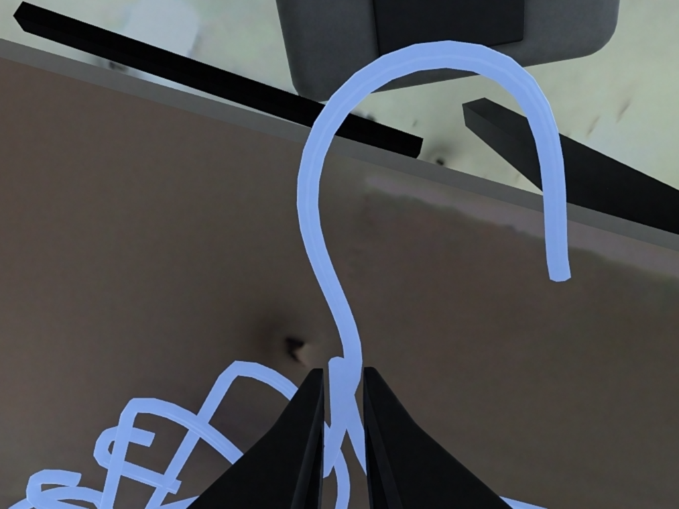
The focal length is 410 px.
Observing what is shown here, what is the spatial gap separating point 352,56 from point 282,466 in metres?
0.621

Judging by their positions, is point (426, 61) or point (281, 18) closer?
point (426, 61)

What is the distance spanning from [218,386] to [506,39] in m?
0.614

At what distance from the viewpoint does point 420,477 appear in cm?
6.2

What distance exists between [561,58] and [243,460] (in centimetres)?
70.7

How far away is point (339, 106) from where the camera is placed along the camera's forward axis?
0.079 m

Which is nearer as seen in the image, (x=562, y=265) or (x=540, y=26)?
(x=562, y=265)

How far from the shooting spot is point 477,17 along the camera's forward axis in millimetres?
559

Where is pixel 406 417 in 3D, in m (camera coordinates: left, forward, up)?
(-0.013, 0.081, -0.032)

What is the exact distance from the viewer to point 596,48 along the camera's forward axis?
58.6 centimetres

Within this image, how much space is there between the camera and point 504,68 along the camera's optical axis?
7.6 cm

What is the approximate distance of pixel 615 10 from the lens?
1.836 ft

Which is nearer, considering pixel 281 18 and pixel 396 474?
pixel 396 474

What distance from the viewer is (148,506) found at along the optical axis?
6.36 inches

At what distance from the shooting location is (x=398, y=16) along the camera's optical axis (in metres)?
0.564

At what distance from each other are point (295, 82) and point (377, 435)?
24.87 inches

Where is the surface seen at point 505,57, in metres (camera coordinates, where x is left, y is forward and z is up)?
(-0.031, 0.076, 0.036)
